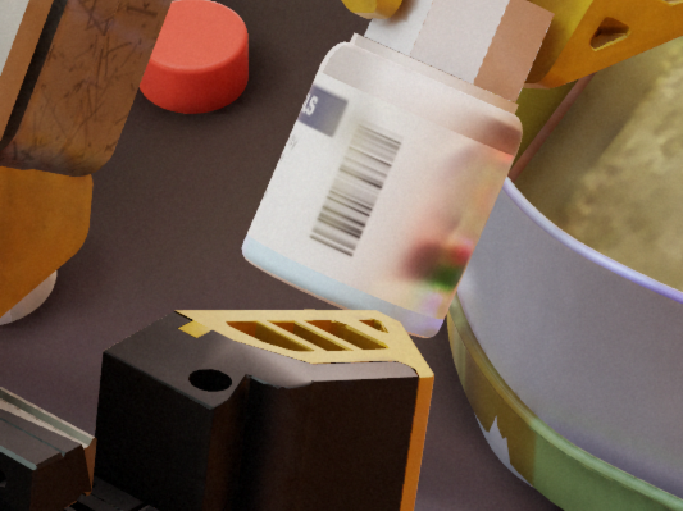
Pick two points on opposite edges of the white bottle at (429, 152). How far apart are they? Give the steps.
Physical size ≈ 3.5 cm
Edge pixels: (306, 99), (503, 184)
Apparent size = √((503 − 306)² + (184 − 99)²) = 215 px
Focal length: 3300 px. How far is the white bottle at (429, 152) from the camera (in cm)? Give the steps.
Depth = focal length × physical size / apparent size = 3300 × 3.5 / 215 = 53.7 cm
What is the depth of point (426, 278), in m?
0.538
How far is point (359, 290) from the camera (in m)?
0.534
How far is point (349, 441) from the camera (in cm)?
46.5
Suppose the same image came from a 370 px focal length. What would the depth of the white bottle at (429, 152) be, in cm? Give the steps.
Depth = focal length × physical size / apparent size = 370 × 3.5 / 215 = 6.0 cm
